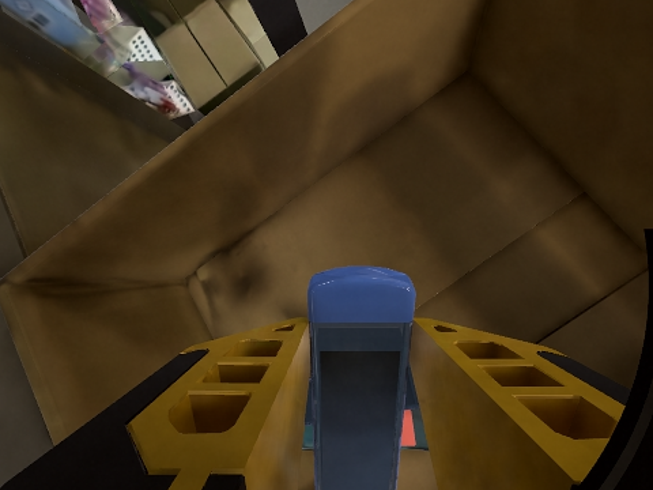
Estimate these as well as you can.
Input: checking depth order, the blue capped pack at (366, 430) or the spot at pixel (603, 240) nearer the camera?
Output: blue capped pack at (366, 430)
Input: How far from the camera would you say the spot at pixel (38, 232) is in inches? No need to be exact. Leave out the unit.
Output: 8
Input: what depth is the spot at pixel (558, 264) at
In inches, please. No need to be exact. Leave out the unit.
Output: 9
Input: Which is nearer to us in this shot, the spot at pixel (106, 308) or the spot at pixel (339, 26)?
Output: spot at pixel (339, 26)
